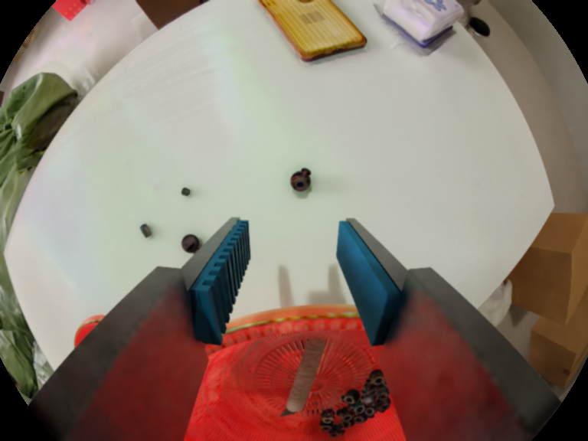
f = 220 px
the wrapped trimming knife near (314,352) distance from viewpoint (millimetres)	167
estimated depth of the yellow phone near (316,22) (millimetres)	167
real distance the wrapped trimming knife near (314,352) to the point at (225,351) (millimetres)	75
farther one between the point at (431,349) and the point at (207,262)	point at (207,262)
